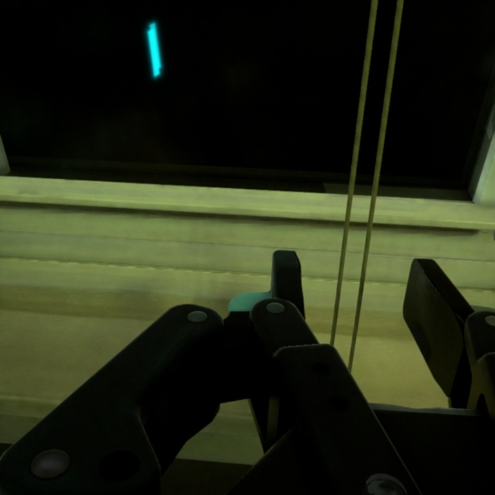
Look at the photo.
My fingers vs the point at (x=54, y=256): how far apart, left to right?
a. right: 14.6 centimeters b. left: 14.6 centimeters
-> b
Going by the picture from the wrist, should the gripper shift up or shift down to point at the point at (x=195, y=446)?
a. up b. down
-> b
how far ahead along the gripper direction is the point at (x=54, y=256)
a. 3.4 centimeters b. 10.4 centimeters c. 5.9 centimeters
-> b
In order to align with the point at (x=195, y=446), should the arm translate left or right?
a. right b. left
-> b
Please estimate how far the point at (x=195, y=446) lies ahead of the gripper tips along its pointing axis.
a. 4.0 centimeters b. 6.6 centimeters
-> b
What is the remaining forward travel for the fingers to reach the point at (x=323, y=254)?
a. 9.4 centimeters b. 32.9 centimeters c. 17.6 centimeters d. 5.1 centimeters
-> a
